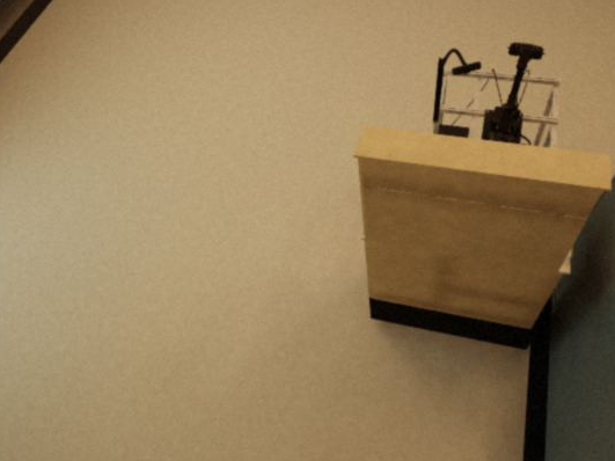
Checking: how far is pixel [502, 309] from my camera right now?
Answer:
The camera is 2.0 m from pixel [502, 309].
What distance separates pixel [403, 445] from the camera?
Answer:
Somewhere near 2.1 m.
Q: distance between pixel [502, 309] and pixel [543, 270]?
Answer:
Approximately 0.3 m.
